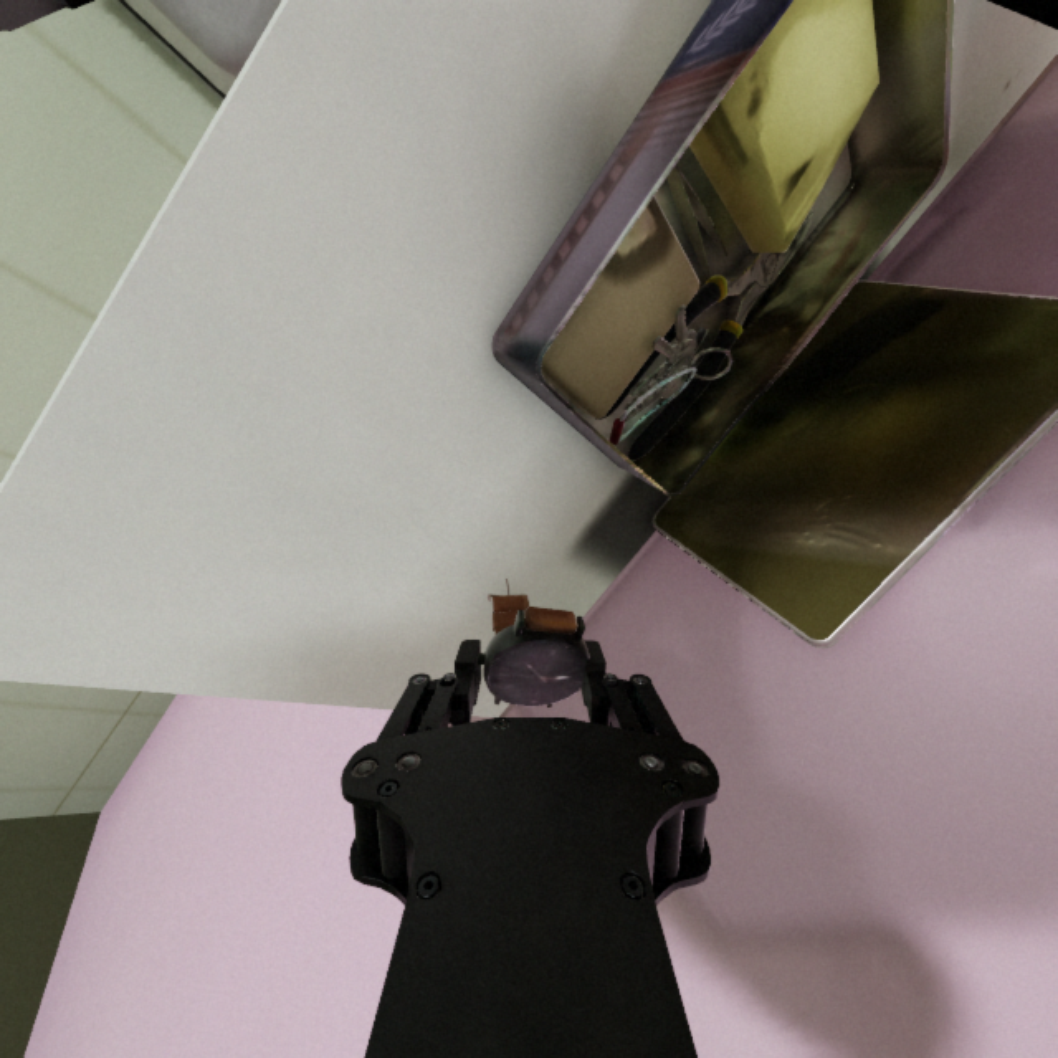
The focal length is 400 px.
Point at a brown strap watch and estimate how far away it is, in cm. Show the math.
Location: (523, 662)
Endpoints: (491, 639), (590, 656)
Size in the image = sqrt((590 - 491)^2 + (656 - 639)^2) = 100 px
True size ≈ 3.8 cm
Distance from the camera = focal length * true size / size in the image = 400 * 3.8 / 100 = 15.2 cm
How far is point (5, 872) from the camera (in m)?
1.108
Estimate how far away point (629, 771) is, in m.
0.096
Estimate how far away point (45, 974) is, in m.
1.020
